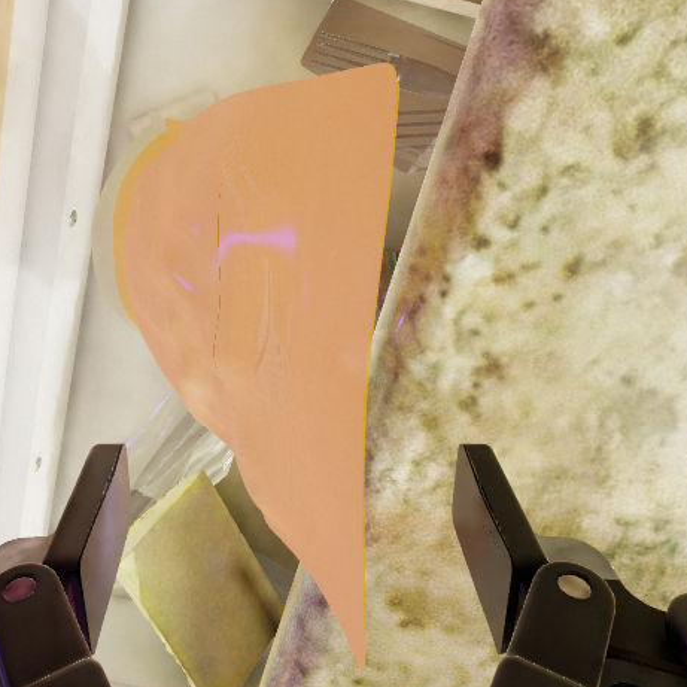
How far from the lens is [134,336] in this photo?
349 mm

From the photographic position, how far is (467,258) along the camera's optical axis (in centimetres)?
20.8

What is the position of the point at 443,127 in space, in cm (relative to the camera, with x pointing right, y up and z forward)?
(3.2, 7.0, 21.1)

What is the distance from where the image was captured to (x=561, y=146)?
0.195 m

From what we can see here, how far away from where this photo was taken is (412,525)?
251mm

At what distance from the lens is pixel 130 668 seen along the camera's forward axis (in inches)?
15.27

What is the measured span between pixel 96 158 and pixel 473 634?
25.7 cm

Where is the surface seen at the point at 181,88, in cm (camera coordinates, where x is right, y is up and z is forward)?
(-7.7, 12.1, 29.5)

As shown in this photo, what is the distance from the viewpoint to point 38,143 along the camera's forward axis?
250 millimetres

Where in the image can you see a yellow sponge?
(175,558)

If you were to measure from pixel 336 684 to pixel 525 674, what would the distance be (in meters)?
0.213

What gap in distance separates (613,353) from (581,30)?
0.102 m

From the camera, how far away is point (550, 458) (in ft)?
0.794

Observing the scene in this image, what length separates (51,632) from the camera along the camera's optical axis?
0.097m

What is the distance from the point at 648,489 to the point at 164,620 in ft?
0.780

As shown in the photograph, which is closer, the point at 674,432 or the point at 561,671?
the point at 561,671

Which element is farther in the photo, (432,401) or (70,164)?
(70,164)
